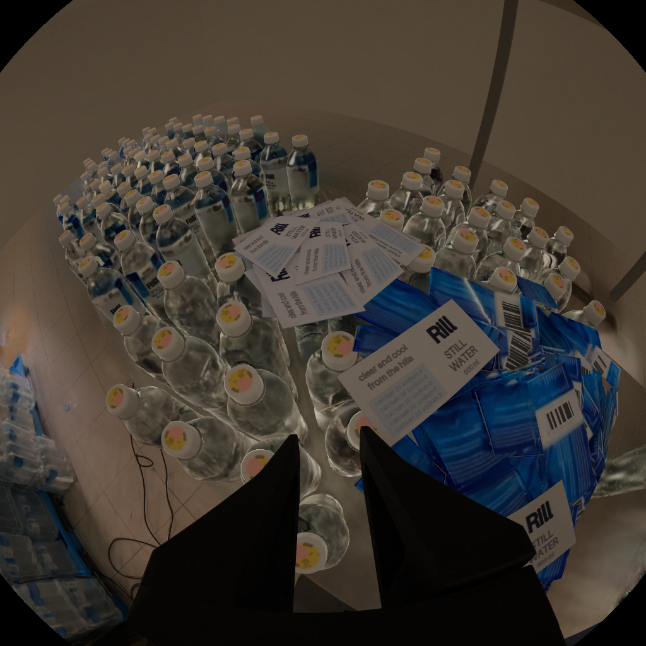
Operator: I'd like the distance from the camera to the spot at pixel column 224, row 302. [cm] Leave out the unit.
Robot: 28.6
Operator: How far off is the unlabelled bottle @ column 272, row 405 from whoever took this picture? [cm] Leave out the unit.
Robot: 22.1
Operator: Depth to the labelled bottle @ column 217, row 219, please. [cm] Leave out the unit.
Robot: 42.1
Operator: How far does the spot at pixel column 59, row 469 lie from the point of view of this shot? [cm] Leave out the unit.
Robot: 91.7
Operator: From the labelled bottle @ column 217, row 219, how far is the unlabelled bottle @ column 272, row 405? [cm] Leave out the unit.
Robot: 33.8
